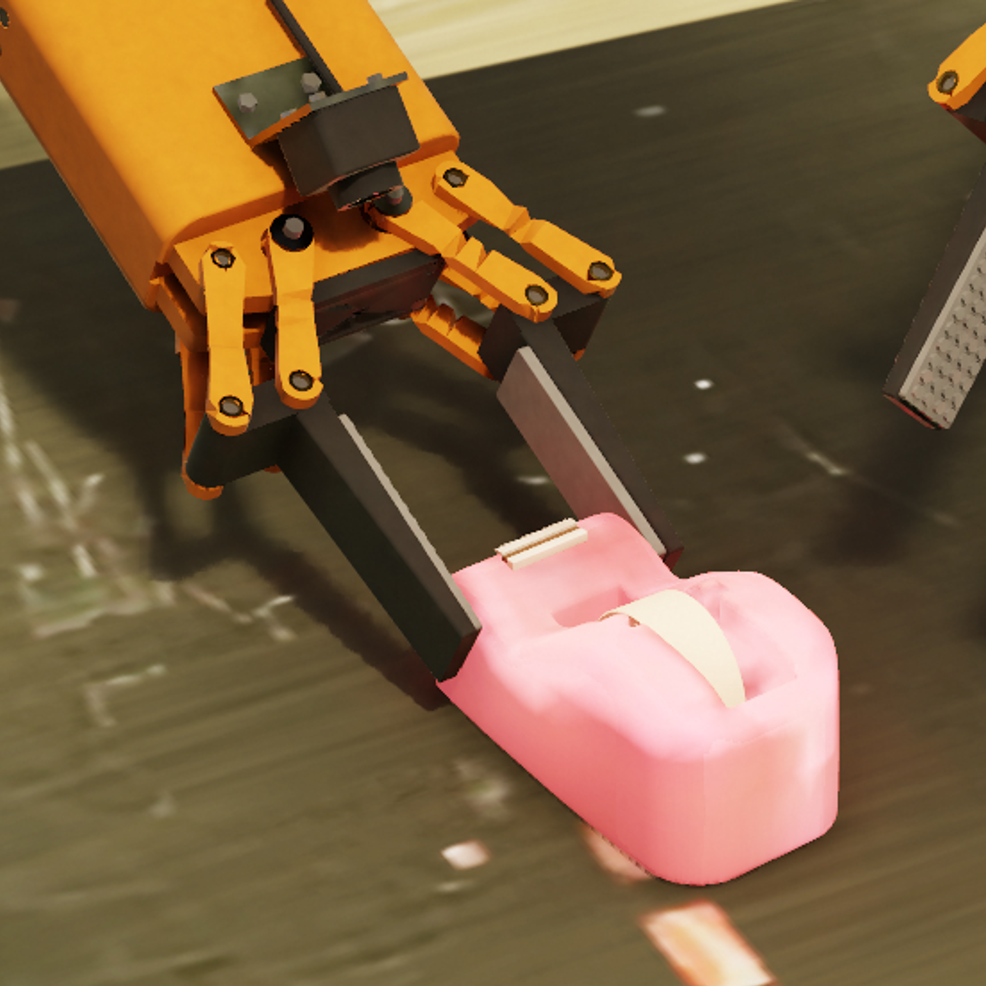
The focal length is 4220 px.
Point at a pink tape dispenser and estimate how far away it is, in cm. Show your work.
Location: (583, 683)
Edges: (497, 548), (830, 825)
Apparent size = sqrt((830 - 497)**2 + (825 - 548)**2) = 433 px
True size ~ 10.1 cm
Distance from the camera = focal length * true size / apparent size = 4220 * 10.1 / 433 = 98.4 cm
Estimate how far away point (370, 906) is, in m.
0.928
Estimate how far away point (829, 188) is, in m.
1.184
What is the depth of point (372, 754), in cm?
97.2
